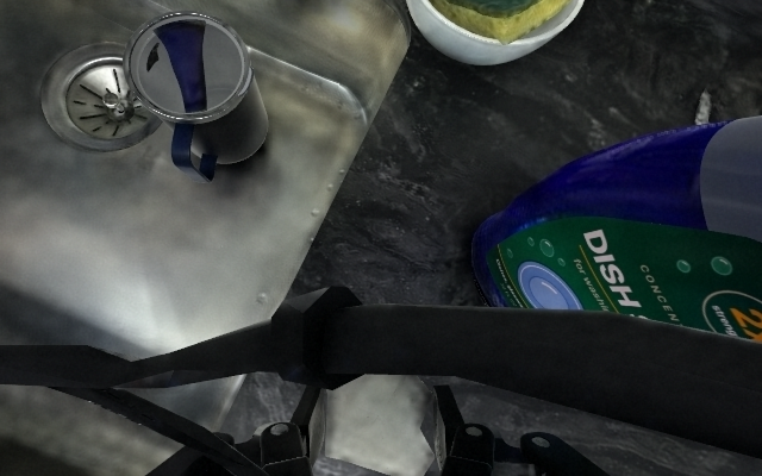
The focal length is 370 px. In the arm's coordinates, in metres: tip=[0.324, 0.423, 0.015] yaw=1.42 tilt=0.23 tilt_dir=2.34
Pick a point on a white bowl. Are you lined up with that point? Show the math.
White bowl: pixel (444, 30)
Spot straight below the gripper: (365, 377)
Error right in the picture ≈ 0.039 m
Error up in the picture ≈ 0.201 m
Picture right, in the arm's axes = (cos(yaw), sin(yaw)) = (cos(1.42), sin(1.42)) = (0.150, 0.989)
Picture up, in the arm's axes = (-sin(yaw), cos(yaw)) = (-0.989, 0.150)
Move = error right × picture right + error up × picture up = 0.039 × (0.150, 0.989) + 0.201 × (-0.989, 0.150) = (-0.193, 0.069) m
New position = tip + move = (0.324, 0.423) + (-0.193, 0.069) = (0.131, 0.492) m
Length of the move = √((-0.193)² + 0.069²) = 0.205 m
Lined up (within 0.02 m)? 0.205 ≥ 0.02, so no
